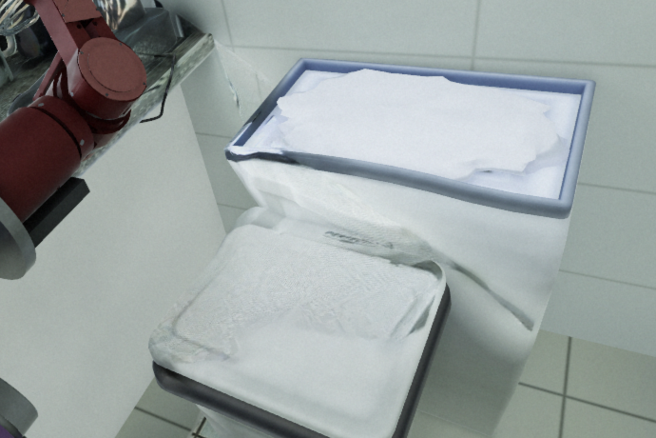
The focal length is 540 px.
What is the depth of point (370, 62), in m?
1.261
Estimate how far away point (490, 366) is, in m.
1.185
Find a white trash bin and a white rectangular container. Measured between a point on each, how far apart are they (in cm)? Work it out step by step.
White trash bin: at (284, 340), depth ~ 92.7 cm
White rectangular container: at (452, 139), depth ~ 97.2 cm
Difference in the image plane ~ 46.8 cm
Depth difference = 97.2 - 92.7 = 4.5 cm
Distance = sqrt(difference in the image plane**2 + depth difference**2) = sqrt(46.8**2 + 4.5**2) = 47.0 cm
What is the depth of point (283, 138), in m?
1.129
